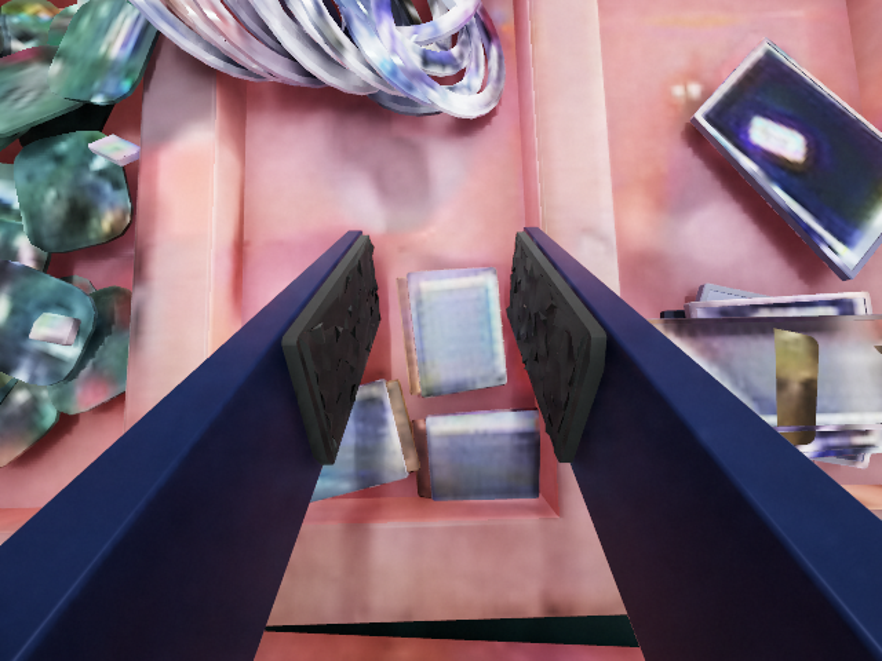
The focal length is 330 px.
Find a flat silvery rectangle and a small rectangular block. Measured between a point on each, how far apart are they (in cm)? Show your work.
Flat silvery rectangle: pixel (794, 401), depth ≈ 8.6 cm
Small rectangular block: pixel (459, 331), depth ≈ 10.0 cm
Gap across the image ≈ 8.7 cm
Depth gap = 10.0 - 8.6 = 1.4 cm
Total distance = sqrt(gap across the image^2 + depth gap^2) = sqrt(8.7^2 + 1.4^2) = 8.8 cm
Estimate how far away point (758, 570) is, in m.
0.022
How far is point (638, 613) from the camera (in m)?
0.036
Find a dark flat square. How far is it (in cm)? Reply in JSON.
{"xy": [806, 165], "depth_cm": 9.9}
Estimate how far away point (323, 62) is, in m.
0.094
